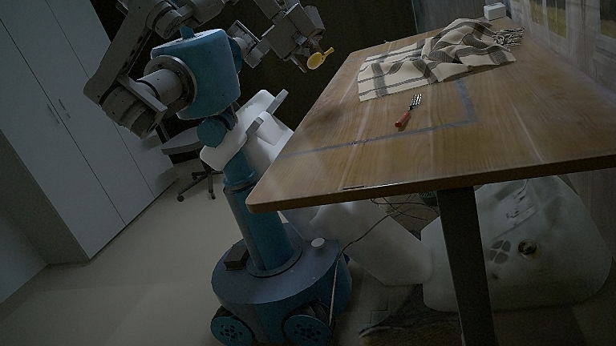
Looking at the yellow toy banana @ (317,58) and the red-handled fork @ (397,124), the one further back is the yellow toy banana.
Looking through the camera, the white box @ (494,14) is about 167.3 centimeters away.
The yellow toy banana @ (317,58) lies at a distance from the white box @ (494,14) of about 103.1 centimeters.
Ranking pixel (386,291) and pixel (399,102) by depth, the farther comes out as pixel (386,291).
